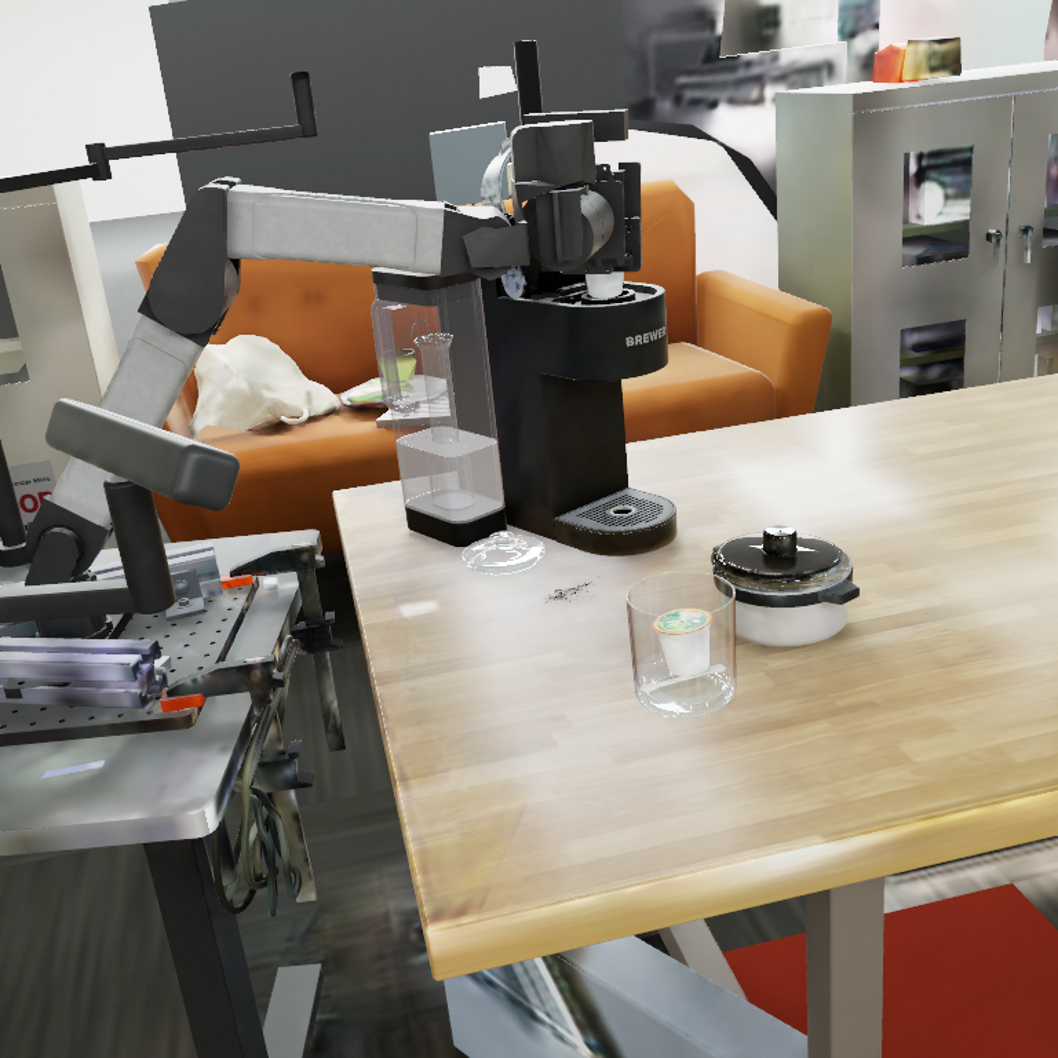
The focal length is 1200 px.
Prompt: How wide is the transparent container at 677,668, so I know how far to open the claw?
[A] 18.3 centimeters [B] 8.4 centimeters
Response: [B] 8.4 centimeters

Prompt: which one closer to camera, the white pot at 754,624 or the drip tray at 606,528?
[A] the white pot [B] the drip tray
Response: [A] the white pot

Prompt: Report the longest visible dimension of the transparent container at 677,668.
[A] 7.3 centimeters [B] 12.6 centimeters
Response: [B] 12.6 centimeters

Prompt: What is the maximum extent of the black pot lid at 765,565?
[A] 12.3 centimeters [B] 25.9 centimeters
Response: [A] 12.3 centimeters

